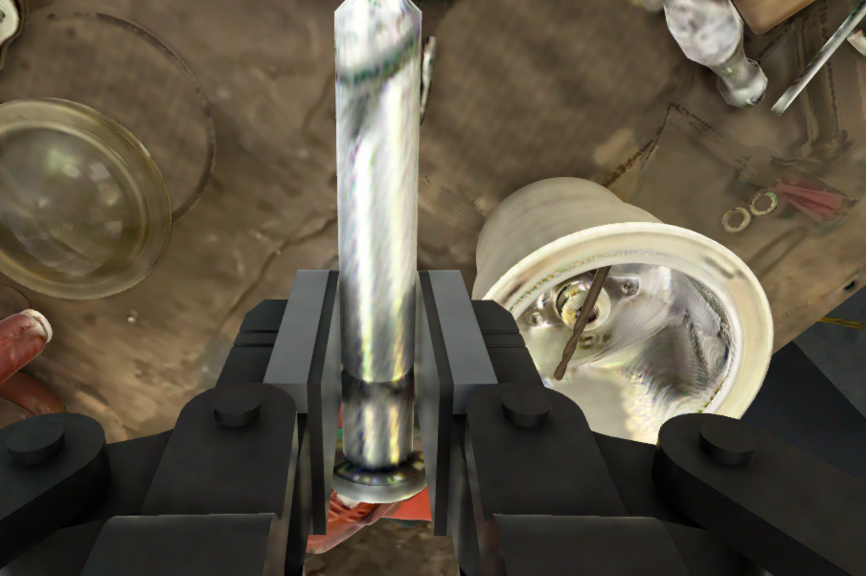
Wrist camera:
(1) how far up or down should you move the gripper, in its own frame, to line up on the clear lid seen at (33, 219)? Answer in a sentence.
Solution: The up/down move of the end effector in its own frame that lines it up with the clear lid seen at (33, 219) is 0.055 m down.
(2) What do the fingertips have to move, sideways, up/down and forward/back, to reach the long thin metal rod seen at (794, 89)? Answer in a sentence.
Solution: Seen from the gripper's frame, the fingertips reach the long thin metal rod seen at (794, 89) by moving 0.179 m right, 0.010 m up and 0.209 m forward.
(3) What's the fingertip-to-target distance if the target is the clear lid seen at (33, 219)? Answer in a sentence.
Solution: The clear lid is located 0.287 m from the end effector's fingertips.
